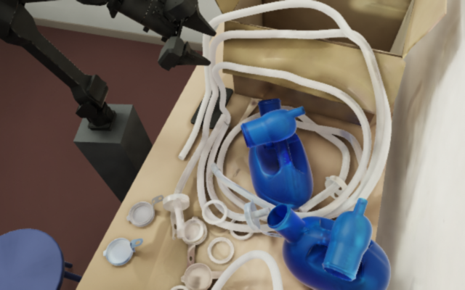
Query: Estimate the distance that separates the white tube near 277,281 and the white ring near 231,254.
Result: The white ring near 231,254 lies at a distance from the white tube near 277,281 of about 23.0 centimeters.
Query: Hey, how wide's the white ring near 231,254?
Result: The white ring near 231,254 is roughly 5.8 centimeters across.
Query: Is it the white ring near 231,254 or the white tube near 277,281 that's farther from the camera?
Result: Comparing the white tube near 277,281 and the white ring near 231,254, the more distant object is the white ring.
